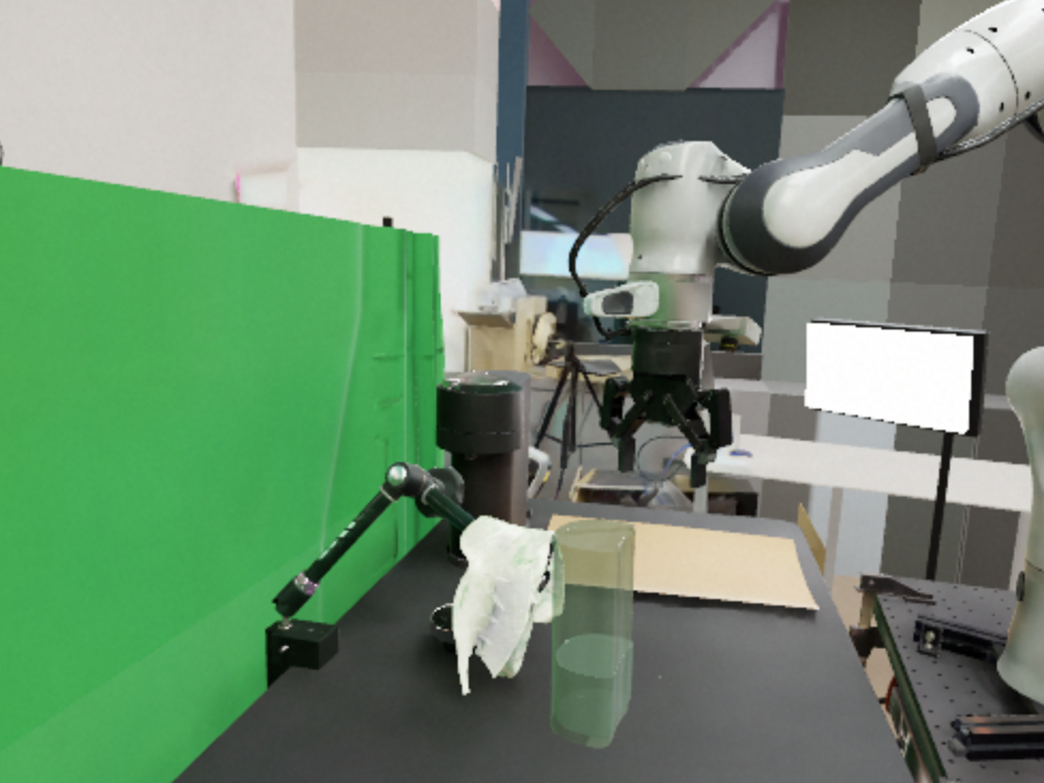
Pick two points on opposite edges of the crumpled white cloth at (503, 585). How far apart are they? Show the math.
True size ≈ 16.8 cm
Endpoints: (499, 675), (506, 522)
Size in pixels = √((506 − 499)² + (675 − 522)²) = 153 px
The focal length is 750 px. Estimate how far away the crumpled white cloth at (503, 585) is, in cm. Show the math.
Distance = focal length × true size ÷ size in pixels = 750 × 16.8 ÷ 153 = 82.4 cm
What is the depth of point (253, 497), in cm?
97.4
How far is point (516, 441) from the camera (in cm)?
118.0
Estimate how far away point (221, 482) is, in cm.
90.7
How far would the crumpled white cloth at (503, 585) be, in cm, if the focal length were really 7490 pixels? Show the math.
Distance = focal length × true size ÷ size in pixels = 7490 × 16.8 ÷ 153 = 822.4 cm
